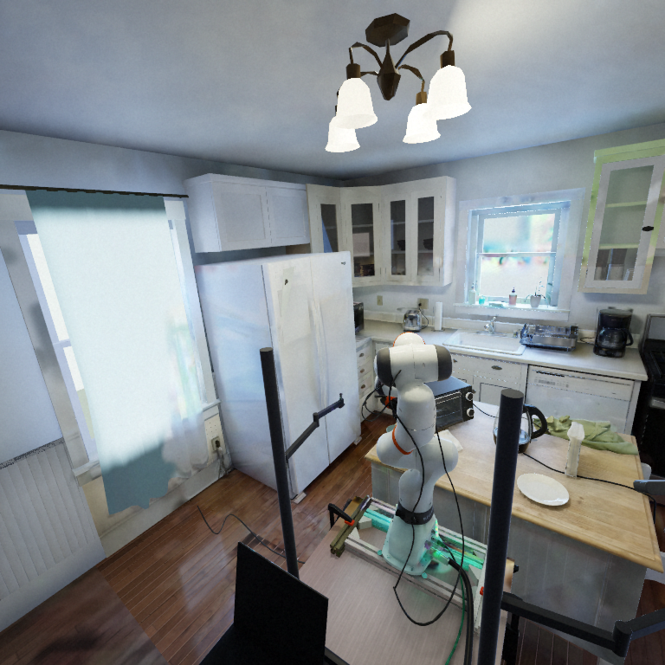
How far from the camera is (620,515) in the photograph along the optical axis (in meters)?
1.178

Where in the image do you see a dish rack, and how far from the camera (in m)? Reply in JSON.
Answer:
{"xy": [548, 340], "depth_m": 2.675}

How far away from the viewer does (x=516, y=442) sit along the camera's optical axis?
57.1cm

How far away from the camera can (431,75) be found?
1.330 m

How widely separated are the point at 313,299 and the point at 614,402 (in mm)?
2219

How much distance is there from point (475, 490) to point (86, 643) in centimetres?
209.8

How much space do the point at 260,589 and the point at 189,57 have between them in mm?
1514

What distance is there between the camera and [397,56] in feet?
3.826

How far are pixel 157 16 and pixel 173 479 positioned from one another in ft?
8.654

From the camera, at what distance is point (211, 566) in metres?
2.069

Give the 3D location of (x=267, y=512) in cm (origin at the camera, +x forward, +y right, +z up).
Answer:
(245.6, -47.4, -132.1)

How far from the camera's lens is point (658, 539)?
6.741ft

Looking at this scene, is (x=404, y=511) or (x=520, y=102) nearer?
(x=404, y=511)

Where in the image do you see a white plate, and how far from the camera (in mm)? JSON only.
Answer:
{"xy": [544, 486], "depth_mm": 1326}

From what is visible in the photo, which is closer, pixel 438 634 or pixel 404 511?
pixel 438 634

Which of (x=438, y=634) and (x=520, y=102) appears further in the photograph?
(x=520, y=102)

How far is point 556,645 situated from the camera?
1.575 m

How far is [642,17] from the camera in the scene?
1034 millimetres

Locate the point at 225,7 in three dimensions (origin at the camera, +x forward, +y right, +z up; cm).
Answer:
(86.4, -27.6, 84.1)
